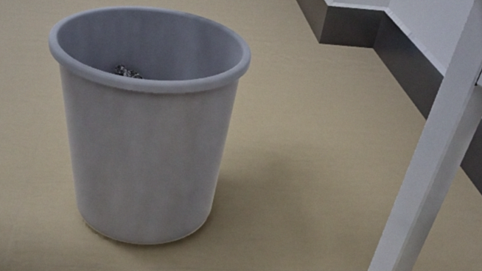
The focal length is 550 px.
What is the maximum extent of the grey trash bin located at [146, 139]?
(A) 495 mm
(B) 1328 mm
(C) 811 mm
(D) 302 mm
(D)
What's the minimum gripper opening that fits around the grey trash bin located at [146, 139]?
(A) 270 mm
(B) 192 mm
(C) 381 mm
(B)
